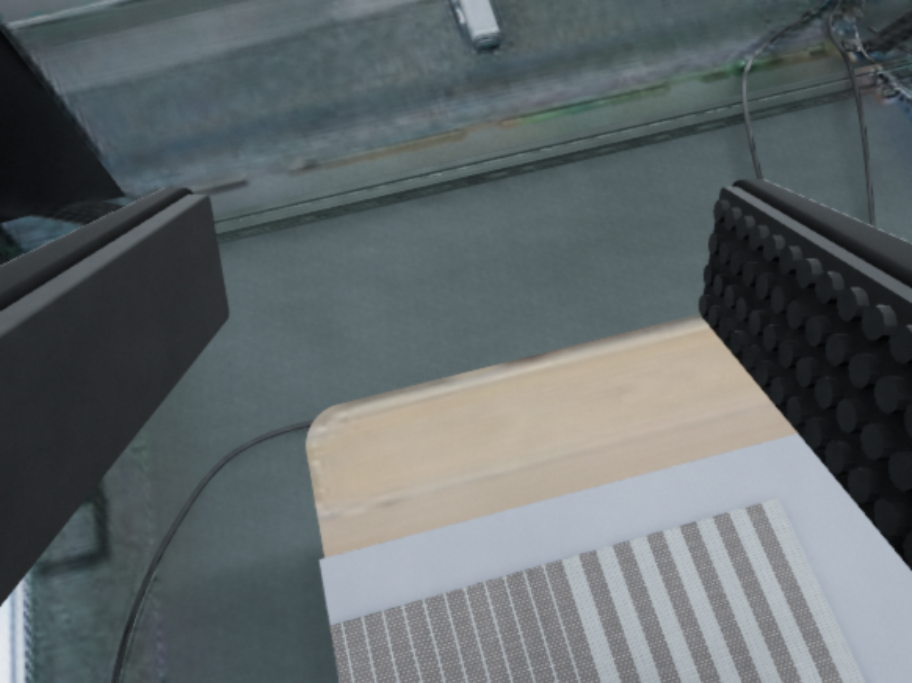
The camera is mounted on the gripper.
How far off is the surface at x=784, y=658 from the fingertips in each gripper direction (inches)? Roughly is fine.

8 in to the right, 12 in down, 6 in forward.

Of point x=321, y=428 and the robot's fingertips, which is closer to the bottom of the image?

Point x=321, y=428.

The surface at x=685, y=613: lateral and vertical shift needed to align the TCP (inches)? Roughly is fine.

6 in to the right, 12 in down.

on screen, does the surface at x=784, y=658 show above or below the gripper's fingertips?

Below.

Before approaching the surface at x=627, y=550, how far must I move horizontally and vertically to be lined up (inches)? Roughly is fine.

4 in to the right, 11 in down.

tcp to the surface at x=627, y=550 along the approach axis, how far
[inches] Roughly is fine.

8 in.

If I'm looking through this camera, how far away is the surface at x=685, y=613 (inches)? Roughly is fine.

15 in.

